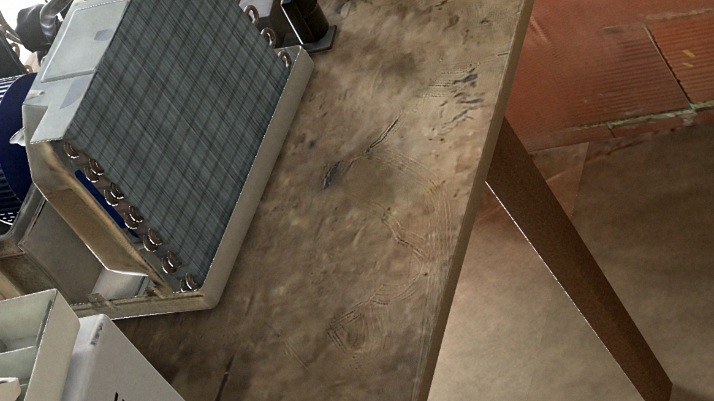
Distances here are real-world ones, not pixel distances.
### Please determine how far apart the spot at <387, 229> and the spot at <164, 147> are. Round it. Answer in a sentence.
The segment joining the spot at <387, 229> and the spot at <164, 147> has a length of 1 ft.

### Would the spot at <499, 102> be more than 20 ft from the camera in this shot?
no

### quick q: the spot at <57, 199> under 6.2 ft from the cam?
no

